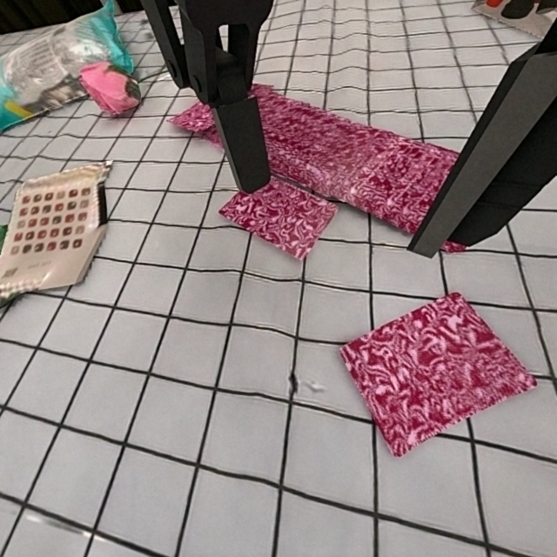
[INFO] deeper of the pink patterned rectangle at pixel column 412, row 370 and the flat rectangular packet at pixel column 37, row 231: The flat rectangular packet
[INFO] distance from camera to pixel column 96, row 371: 11.5 centimeters
[INFO] measured distance the flat rectangular packet at pixel column 37, row 231 to the pink rose flower at pixel column 116, row 86: 18.5 centimeters
[INFO] the pink rose flower at pixel column 116, row 86 depth from viewpoint: 19.0 centimeters
[INFO] direct distance the pink patterned rectangle at pixel column 412, row 370–pixel column 353, row 460: 5.9 centimeters
